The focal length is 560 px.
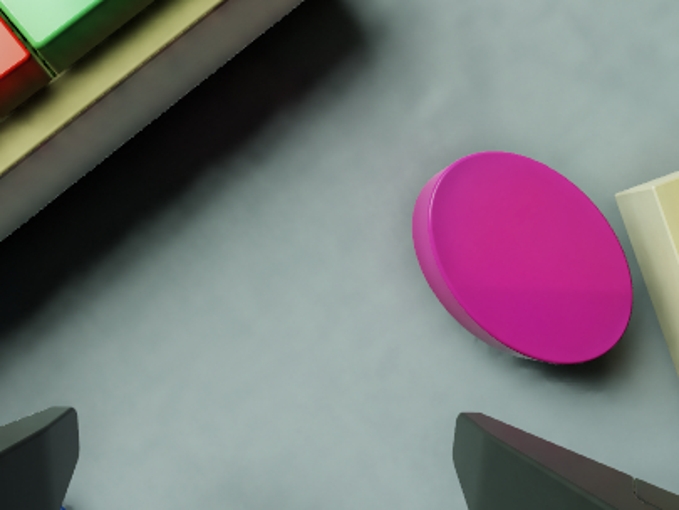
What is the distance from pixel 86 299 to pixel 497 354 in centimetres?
10.5

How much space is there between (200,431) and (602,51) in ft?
0.477

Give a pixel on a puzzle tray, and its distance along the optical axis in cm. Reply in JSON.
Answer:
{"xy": [205, 9], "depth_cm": 11.5}

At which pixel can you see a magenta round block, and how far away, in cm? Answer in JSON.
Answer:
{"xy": [507, 213], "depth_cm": 13.7}

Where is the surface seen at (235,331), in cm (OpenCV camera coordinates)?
(-2.6, 1.9, 13.8)

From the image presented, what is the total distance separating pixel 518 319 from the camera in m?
0.135

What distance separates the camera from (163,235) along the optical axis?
0.138 metres

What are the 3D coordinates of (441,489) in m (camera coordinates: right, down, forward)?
(0.026, 0.060, 0.144)

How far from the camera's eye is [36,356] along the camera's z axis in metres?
0.130

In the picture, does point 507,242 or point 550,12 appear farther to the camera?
point 550,12

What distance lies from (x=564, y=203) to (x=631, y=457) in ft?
0.235

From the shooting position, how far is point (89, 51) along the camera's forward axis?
0.110 m

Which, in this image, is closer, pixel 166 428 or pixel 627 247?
pixel 166 428

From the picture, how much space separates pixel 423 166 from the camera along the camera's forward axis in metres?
0.150

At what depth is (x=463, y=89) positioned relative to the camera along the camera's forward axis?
0.153 meters

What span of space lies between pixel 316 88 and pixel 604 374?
107 millimetres

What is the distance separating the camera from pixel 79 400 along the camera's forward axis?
0.131 m

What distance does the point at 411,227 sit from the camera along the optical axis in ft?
0.486
